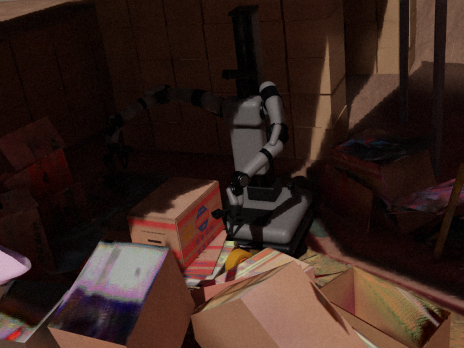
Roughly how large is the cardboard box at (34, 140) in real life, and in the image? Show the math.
Physical size ≈ 37.4 cm
Opposite edges: (0, 157), (56, 130)
Size in the image = √((56 − 0)² + (157 − 130)²) = 62 px
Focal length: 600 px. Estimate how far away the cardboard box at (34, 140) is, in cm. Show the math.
Distance = focal length × physical size ÷ size in the image = 600 × 37.4 ÷ 62 = 361.9 cm
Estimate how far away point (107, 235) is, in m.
3.22
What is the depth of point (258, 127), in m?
2.95
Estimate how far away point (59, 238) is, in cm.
359.9
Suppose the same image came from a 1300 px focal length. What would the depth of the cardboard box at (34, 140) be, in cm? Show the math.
Distance = focal length × physical size ÷ size in the image = 1300 × 37.4 ÷ 62 = 784.2 cm
